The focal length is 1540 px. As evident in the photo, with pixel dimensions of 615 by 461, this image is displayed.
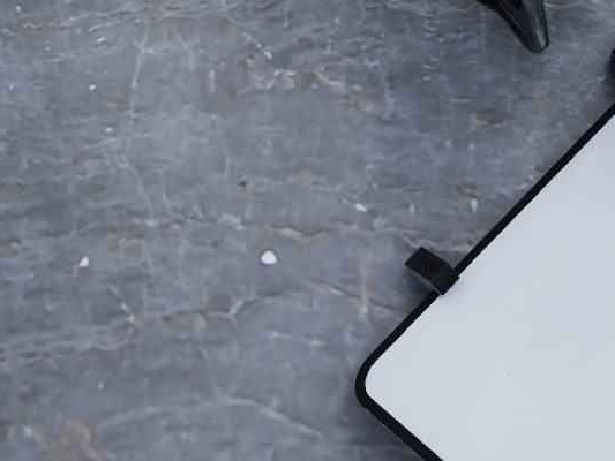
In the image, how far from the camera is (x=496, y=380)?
0.719 metres

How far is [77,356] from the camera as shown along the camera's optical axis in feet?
2.655

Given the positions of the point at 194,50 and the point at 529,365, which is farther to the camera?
the point at 194,50

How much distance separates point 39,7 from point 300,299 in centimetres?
22.1

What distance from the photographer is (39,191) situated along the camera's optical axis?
83.0 centimetres

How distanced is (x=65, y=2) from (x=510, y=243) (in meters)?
0.283

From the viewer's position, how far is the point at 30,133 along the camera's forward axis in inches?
32.95

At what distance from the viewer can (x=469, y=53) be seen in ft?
2.718

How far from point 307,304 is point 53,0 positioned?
0.223 meters

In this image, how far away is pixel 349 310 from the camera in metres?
0.804

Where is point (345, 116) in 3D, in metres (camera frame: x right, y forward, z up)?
(0.020, 0.826, 0.061)

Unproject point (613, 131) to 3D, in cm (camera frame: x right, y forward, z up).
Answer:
(15.6, 78.2, 5.0)

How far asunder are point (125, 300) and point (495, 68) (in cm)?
23.4

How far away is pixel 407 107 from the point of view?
824 millimetres

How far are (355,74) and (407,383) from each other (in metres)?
0.180

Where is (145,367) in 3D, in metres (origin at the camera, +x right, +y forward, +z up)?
(-0.085, 0.805, -0.072)

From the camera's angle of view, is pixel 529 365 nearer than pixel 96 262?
Yes

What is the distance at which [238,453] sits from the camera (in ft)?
2.599

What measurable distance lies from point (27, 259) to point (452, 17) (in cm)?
26.4

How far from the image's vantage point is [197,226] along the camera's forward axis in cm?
81.9
